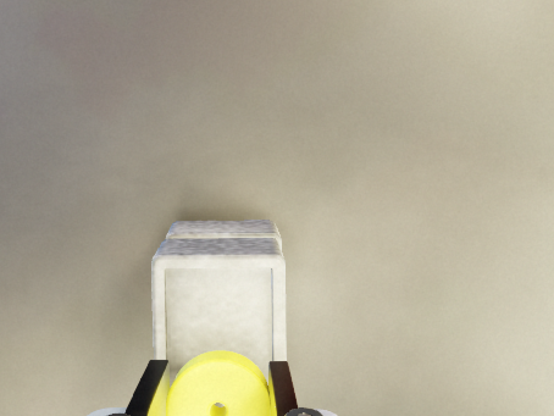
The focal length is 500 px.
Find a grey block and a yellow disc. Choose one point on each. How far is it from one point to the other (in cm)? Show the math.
Grey block: pixel (212, 232), depth ≈ 21.5 cm
Yellow disc: pixel (193, 395), depth ≈ 16.7 cm
Gap in the image plane ≈ 4.6 cm
Depth gap = 21.5 − 16.7 = 4.8 cm
Straight-line distance = √(gap in the image plane² + depth gap²) = √(4.6² + 4.8²) = 6.6 cm
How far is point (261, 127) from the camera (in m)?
0.239
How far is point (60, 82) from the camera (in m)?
0.238
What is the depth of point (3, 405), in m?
0.247
